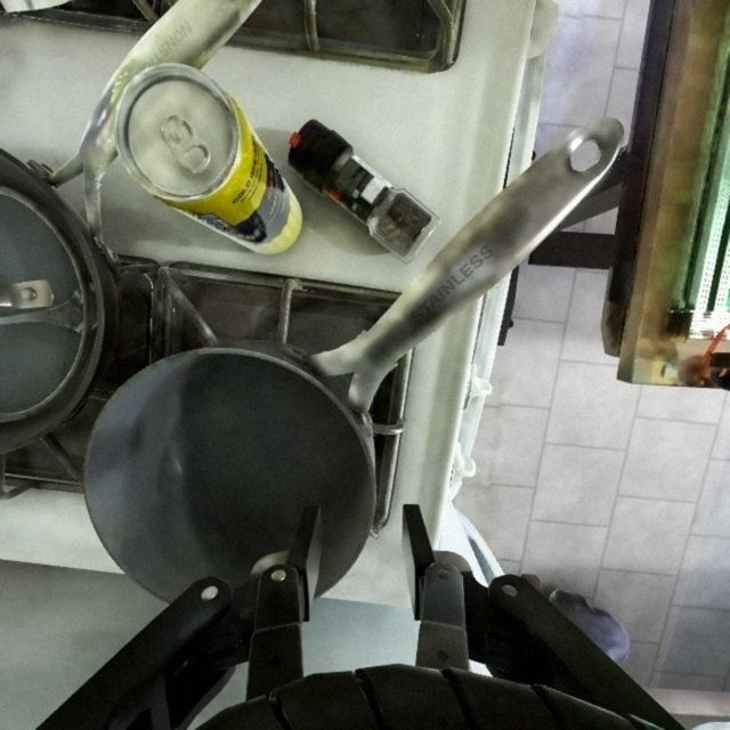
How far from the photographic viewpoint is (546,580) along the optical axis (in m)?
1.356

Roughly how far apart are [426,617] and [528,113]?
0.491 meters

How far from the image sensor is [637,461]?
1.279 metres

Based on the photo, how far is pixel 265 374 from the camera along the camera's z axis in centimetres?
26.8

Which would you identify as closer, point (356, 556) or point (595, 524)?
point (356, 556)

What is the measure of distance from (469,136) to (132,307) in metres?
0.328

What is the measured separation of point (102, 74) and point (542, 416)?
135.7 centimetres

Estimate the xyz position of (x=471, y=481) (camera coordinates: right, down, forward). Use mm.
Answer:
(395, 433, 1294)

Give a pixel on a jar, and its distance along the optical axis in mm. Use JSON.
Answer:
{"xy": [416, 220], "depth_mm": 250}

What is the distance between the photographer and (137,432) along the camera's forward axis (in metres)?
0.235

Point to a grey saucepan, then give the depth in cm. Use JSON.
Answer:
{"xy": [235, 484], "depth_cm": 28.3}

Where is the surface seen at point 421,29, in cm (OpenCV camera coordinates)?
(4.6, -27.3, 28.4)

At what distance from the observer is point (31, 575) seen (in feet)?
1.160

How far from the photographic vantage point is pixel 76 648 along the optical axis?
0.953 feet

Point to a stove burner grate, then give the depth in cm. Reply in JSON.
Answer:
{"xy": [240, 37], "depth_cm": 26.6}

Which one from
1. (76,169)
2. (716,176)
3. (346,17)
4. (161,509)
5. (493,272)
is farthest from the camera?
(716,176)

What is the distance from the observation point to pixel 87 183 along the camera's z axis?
201 mm

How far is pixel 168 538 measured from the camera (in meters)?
0.240

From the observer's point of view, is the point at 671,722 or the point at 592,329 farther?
the point at 592,329

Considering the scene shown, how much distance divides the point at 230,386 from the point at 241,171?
0.161 meters

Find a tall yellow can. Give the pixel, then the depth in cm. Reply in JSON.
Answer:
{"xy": [204, 169], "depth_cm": 15.1}
